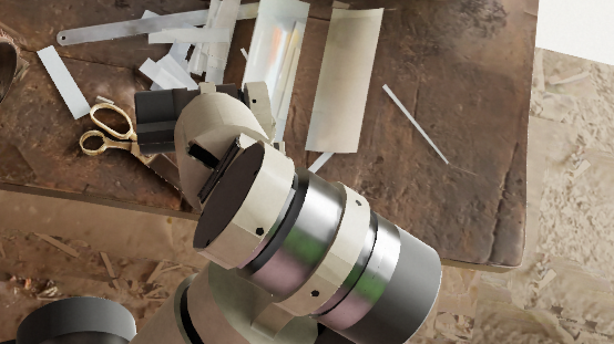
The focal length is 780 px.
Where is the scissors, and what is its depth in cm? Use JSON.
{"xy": [152, 162], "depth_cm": 105.2}
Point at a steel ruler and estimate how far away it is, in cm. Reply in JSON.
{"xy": [124, 27], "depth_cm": 111.9}
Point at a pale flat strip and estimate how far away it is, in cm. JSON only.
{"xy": [173, 68], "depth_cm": 110.3}
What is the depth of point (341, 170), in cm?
108.0
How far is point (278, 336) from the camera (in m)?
0.49
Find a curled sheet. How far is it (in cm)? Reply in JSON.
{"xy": [343, 92], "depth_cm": 110.7}
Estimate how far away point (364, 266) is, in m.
0.46
